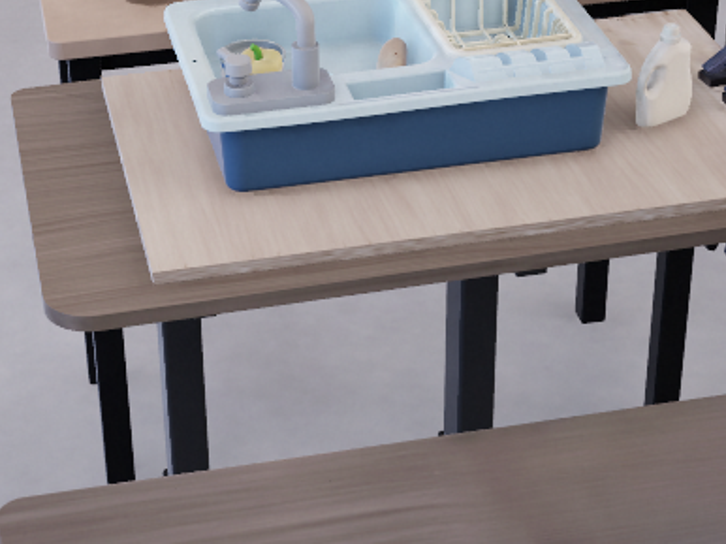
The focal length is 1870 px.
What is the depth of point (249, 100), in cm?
163.3
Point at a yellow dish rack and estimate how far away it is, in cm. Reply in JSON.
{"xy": [565, 29], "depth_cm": 174.5}
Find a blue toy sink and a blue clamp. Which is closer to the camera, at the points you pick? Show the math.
Blue toy sink: pixel (256, 134), depth: about 164.8 cm
Blue clamp: pixel (713, 72), depth: about 181.7 cm
Comparison: 164.8 < 181.7
Closer: blue toy sink
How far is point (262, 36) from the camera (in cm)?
185.8
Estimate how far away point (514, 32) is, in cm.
187.6
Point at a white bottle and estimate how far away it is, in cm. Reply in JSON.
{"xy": [672, 87], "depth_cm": 174.1}
